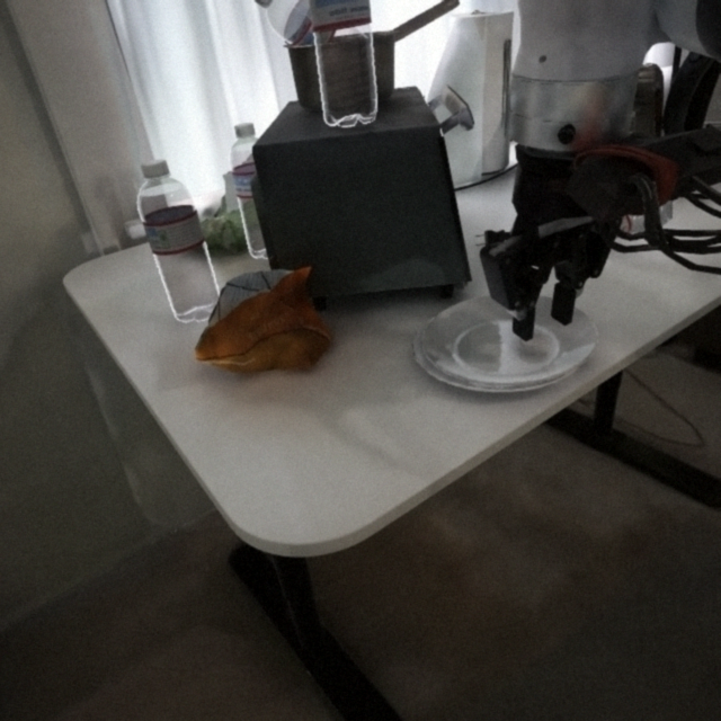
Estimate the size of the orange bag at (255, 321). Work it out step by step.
Physical size ≈ 12.4 cm
Edges: (207, 326), (318, 316)
Apparent size = √((318 − 207)² + (326 − 316)²) = 111 px
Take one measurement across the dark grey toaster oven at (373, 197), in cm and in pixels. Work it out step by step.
Physical size ≈ 22.9 cm
Edges: (255, 209), (453, 189)
Apparent size = √((453 − 255)² + (209 − 189)²) = 199 px
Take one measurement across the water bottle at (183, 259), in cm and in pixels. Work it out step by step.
Physical size ≈ 17.6 cm
Edges: (156, 178), (204, 319)
Apparent size = √((204 − 156)² + (319 − 178)²) = 149 px
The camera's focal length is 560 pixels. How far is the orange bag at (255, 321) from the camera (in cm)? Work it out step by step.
Depth = focal length × physical size / apparent size = 560 × 12.4 / 111 = 62.6 cm
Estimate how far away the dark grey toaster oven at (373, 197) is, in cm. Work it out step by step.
Depth = focal length × physical size / apparent size = 560 × 22.9 / 199 = 64.4 cm
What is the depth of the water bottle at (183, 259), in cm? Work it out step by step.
Depth = focal length × physical size / apparent size = 560 × 17.6 / 149 = 66.1 cm
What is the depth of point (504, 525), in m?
1.319
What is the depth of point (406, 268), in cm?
66.2
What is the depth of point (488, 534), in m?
1.303
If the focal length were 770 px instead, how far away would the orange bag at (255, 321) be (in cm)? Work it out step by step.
Depth = focal length × physical size / apparent size = 770 × 12.4 / 111 = 86.0 cm
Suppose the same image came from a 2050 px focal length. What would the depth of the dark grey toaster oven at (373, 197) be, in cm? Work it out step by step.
Depth = focal length × physical size / apparent size = 2050 × 22.9 / 199 = 235.9 cm
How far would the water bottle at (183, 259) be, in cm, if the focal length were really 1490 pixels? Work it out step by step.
Depth = focal length × physical size / apparent size = 1490 × 17.6 / 149 = 176.0 cm
